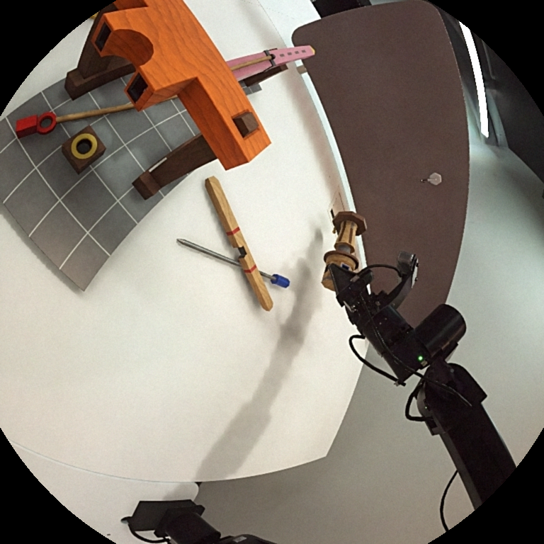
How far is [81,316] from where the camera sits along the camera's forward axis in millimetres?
112

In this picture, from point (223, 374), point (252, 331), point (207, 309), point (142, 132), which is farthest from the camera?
point (252, 331)

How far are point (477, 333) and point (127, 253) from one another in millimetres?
1663

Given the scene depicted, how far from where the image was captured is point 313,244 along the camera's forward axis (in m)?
0.397

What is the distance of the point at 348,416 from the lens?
1.003m

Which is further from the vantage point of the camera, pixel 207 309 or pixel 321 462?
pixel 321 462

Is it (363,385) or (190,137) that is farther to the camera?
(363,385)

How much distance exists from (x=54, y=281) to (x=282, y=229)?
28.1 centimetres

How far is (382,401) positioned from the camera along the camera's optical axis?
3.177ft

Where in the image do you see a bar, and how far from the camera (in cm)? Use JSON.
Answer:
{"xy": [211, 186], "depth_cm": 19.3}

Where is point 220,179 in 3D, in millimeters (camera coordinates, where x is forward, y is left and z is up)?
(213, 55, 99)

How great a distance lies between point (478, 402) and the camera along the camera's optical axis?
0.384 ft

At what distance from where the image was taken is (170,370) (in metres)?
0.177

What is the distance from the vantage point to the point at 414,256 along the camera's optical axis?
0.248 metres

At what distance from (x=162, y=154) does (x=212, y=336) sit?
0.186 meters

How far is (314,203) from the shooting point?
0.394 m

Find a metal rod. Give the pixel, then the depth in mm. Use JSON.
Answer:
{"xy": [187, 243], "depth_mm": 183}

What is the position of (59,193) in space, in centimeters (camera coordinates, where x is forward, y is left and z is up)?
(8.5, 13.8, 5.1)

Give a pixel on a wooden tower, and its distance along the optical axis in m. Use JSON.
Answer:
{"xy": [346, 260], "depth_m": 0.325}

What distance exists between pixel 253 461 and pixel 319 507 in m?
1.045
